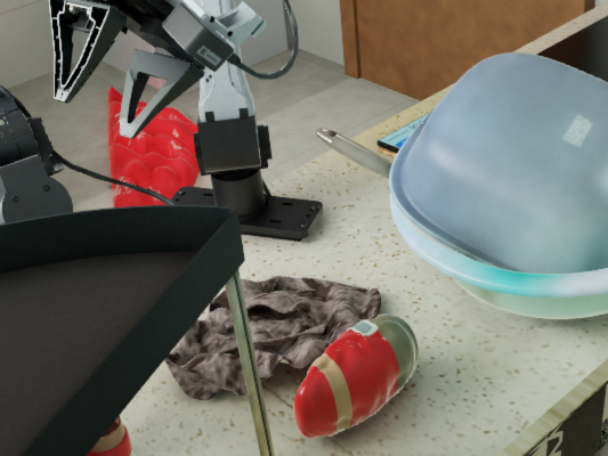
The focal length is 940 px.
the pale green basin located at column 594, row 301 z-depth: 90.0 centimetres.
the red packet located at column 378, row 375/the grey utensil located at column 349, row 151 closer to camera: The red packet.
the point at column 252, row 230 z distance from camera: 115.1 centimetres.
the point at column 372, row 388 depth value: 84.8 centimetres.
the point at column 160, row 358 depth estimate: 55.6 centimetres.
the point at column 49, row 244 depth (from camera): 63.2 centimetres.
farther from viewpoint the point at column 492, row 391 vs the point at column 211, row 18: The point at column 492, row 391.
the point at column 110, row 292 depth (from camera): 60.6 centimetres.
